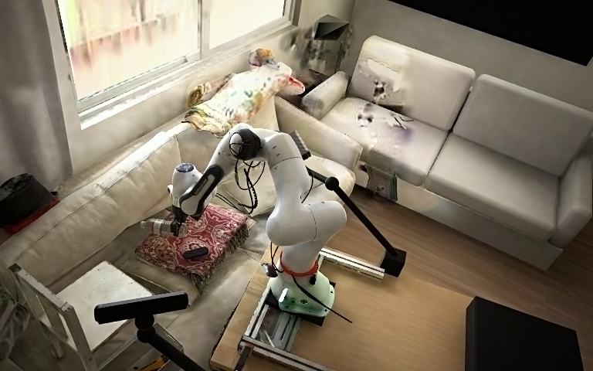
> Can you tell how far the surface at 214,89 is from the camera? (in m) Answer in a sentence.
It's 2.48 m away.
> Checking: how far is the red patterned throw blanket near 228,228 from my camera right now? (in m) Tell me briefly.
Around 2.05 m.
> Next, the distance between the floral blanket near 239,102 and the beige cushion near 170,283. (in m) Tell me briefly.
1.06 m or so.
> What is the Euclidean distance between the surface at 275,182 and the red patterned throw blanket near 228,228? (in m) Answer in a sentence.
The distance is about 0.79 m.
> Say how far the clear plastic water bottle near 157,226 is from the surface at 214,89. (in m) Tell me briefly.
Around 0.95 m.
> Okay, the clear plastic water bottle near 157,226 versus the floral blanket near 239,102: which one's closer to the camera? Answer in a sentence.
That would be the clear plastic water bottle.
